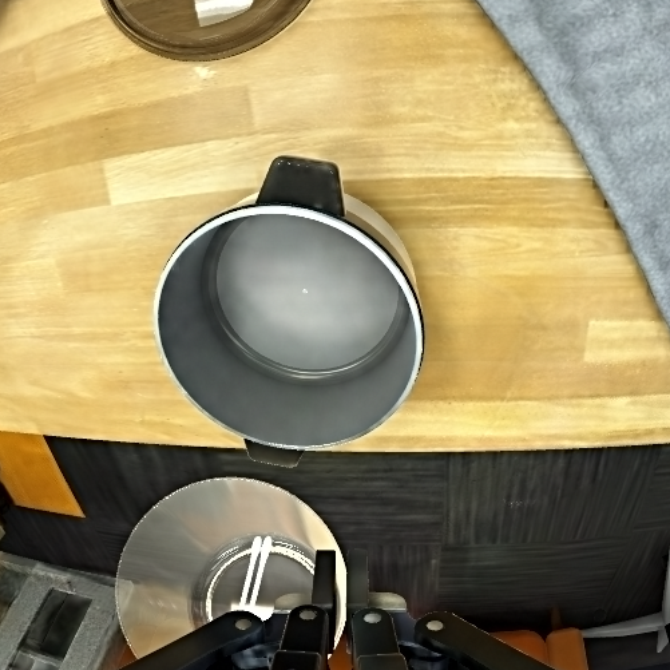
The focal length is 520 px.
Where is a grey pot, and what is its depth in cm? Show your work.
Pixel: (335, 312)
Endpoints: (195, 407), (395, 233)
Apparent size = √((395 − 195)² + (407 − 233)²) = 265 px
True size ≈ 13.1 cm
Distance = focal length × true size / apparent size = 520 × 13.1 / 265 = 25.7 cm
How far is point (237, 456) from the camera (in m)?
1.375
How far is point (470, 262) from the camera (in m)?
0.263
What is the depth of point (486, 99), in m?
0.220
